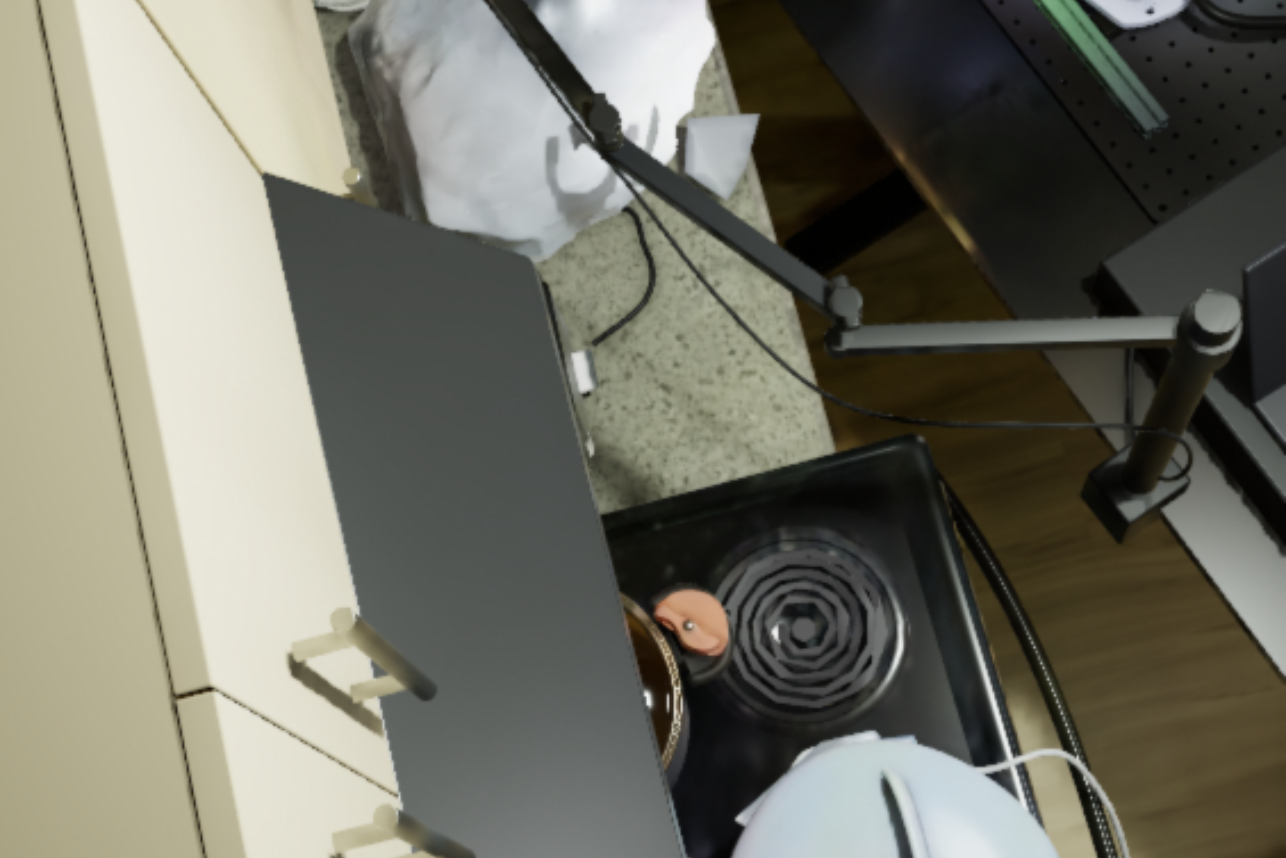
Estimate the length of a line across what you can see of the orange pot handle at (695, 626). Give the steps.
True size ~ 8.4 cm
Edges: (676, 585), (718, 675)
Size in pixels = sqrt((718 - 676)**2 + (675 - 585)**2) = 99 px
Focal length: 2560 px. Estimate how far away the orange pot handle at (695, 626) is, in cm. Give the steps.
Distance = focal length * true size / size in pixels = 2560 * 8.4 / 99 = 217.2 cm
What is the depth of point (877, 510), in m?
2.293
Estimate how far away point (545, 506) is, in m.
1.482
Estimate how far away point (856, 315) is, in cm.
183.7
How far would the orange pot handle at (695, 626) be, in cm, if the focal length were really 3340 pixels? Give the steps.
Distance = focal length * true size / size in pixels = 3340 * 8.4 / 99 = 283.4 cm
